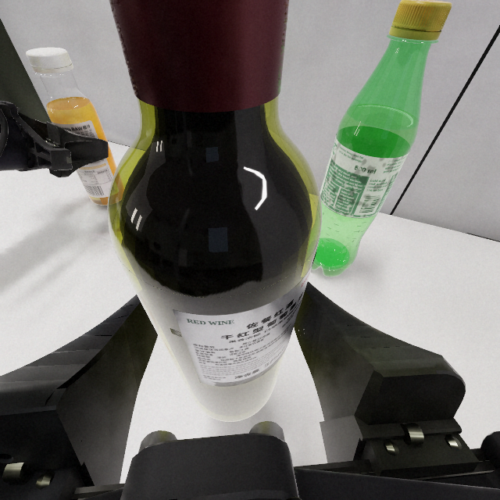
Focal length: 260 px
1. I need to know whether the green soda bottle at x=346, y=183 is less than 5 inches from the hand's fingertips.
No.
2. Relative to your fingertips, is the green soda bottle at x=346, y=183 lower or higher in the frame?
Higher.
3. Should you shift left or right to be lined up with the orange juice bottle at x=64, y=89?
Left.
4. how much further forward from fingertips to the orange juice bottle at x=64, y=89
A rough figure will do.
10 inches.
